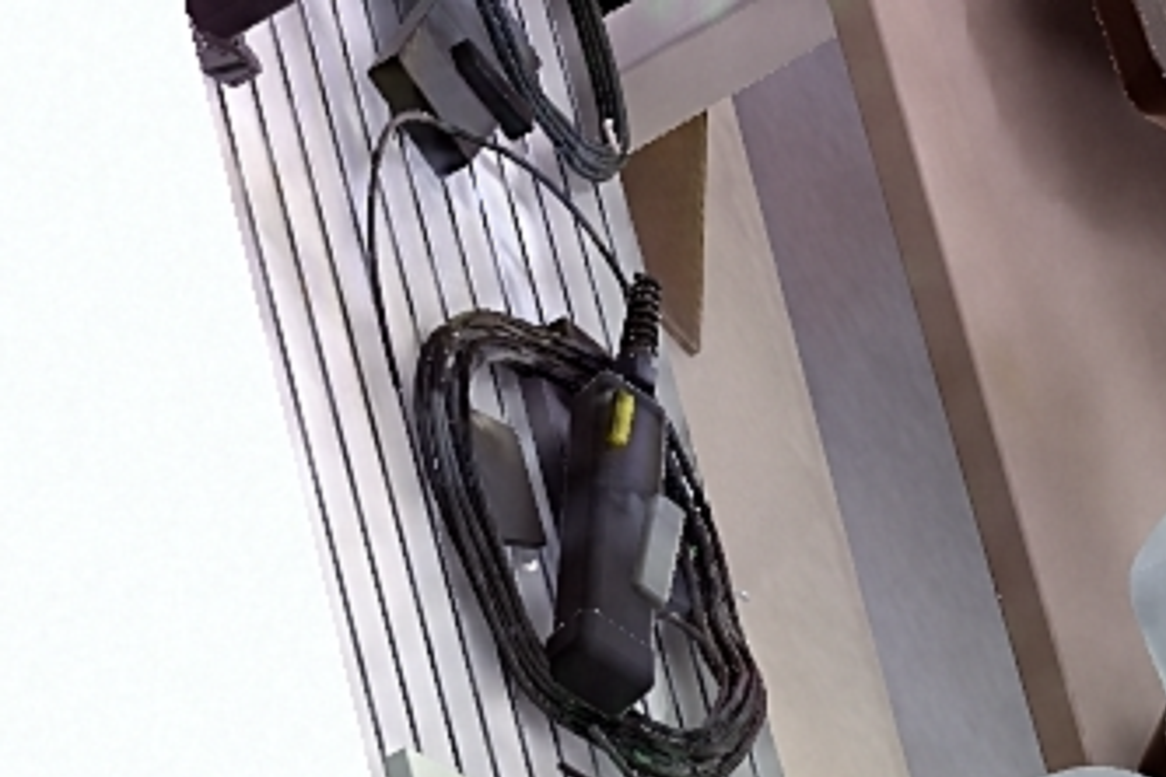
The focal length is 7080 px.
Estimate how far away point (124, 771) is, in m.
2.55
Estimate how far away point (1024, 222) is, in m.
3.45
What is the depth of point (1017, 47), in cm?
355.6
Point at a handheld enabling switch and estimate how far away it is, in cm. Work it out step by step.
Location: (597, 568)
Edge pixels: (564, 489), (668, 499)
Span in pixels = √((668 − 564)² + (499 − 489)²) = 104 px
Actual span ≈ 4.7 cm
Distance = focal length × actual span ÷ span in pixels = 7080 × 4.7 ÷ 104 = 320.0 cm
